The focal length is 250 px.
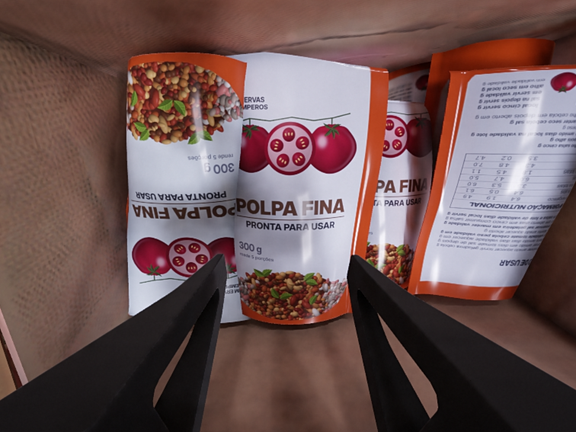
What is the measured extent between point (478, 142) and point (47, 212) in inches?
9.20

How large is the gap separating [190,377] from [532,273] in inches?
9.80

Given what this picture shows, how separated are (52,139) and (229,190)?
0.087 meters

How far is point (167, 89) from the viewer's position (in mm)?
123

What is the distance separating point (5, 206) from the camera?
90 mm

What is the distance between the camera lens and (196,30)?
10.5cm

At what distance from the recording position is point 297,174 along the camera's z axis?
149 mm

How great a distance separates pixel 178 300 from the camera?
6.8 centimetres

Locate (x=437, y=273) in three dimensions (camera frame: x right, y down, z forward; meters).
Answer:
(0.112, 0.043, 0.193)

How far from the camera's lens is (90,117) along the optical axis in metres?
0.133

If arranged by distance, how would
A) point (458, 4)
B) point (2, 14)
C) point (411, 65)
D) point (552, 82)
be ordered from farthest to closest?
point (411, 65) > point (552, 82) > point (458, 4) > point (2, 14)

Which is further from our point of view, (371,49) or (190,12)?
(371,49)

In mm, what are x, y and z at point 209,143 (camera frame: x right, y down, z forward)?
(-45, -41, 136)

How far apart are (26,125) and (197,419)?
0.133 m

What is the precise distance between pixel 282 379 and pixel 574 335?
0.638ft

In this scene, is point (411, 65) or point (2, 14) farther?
point (411, 65)

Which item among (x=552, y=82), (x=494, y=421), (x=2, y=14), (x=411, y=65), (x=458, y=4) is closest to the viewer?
(x=494, y=421)

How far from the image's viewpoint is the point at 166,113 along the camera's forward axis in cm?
12.7

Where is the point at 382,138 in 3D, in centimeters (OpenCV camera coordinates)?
(5.6, -4.7, 15.1)

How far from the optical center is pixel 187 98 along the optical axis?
126 millimetres

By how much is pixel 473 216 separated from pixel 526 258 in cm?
5.3

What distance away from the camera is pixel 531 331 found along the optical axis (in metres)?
0.178

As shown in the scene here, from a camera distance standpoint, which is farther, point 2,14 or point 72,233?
point 72,233
